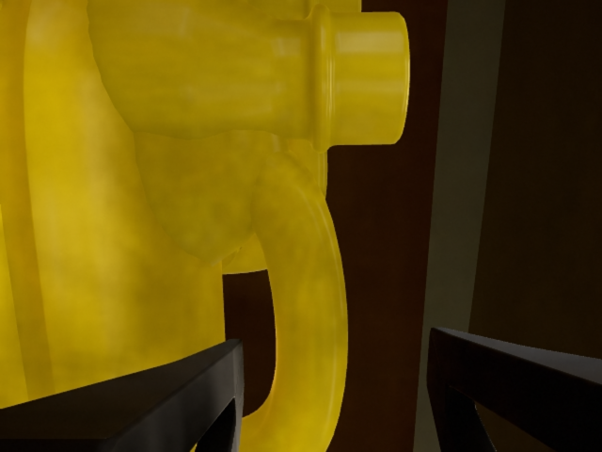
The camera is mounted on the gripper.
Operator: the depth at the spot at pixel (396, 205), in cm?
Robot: 50.9 cm, roughly.
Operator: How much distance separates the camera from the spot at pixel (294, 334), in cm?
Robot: Roughly 13.6 cm.
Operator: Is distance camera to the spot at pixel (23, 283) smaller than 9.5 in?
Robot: Yes.
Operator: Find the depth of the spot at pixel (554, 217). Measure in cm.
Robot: I'd say 27.6 cm.
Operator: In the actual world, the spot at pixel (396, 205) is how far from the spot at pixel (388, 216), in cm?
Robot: About 1.2 cm apart.
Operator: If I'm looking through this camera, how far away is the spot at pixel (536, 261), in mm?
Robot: Depth: 297 mm.
